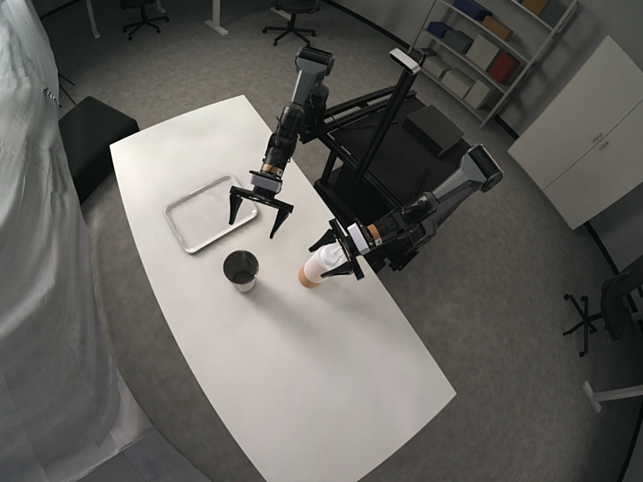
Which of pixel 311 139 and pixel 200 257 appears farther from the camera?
pixel 311 139

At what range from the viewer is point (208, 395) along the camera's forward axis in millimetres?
630

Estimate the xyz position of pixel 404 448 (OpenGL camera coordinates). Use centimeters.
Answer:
(46.7, -116.5, -129.1)

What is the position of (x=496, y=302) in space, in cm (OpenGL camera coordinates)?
(127.5, -45.0, -181.9)

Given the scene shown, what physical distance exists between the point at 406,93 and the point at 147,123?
2033 millimetres

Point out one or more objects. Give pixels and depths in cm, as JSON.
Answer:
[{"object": "steel cup", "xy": [245, 274], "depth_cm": 79.1}]

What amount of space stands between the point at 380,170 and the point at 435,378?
0.79 m

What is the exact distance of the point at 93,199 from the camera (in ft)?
4.96

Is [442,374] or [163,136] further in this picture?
[163,136]

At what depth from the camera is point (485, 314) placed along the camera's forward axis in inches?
69.19

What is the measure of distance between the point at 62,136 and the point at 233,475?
94.63 inches

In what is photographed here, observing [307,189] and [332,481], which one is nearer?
[332,481]

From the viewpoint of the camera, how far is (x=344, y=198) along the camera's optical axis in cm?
155.1

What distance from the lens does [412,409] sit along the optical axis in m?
0.71

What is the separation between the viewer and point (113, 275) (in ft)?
4.47

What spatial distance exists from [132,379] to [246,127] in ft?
4.46

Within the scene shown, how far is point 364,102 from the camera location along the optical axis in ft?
4.25

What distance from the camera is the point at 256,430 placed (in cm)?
61.8
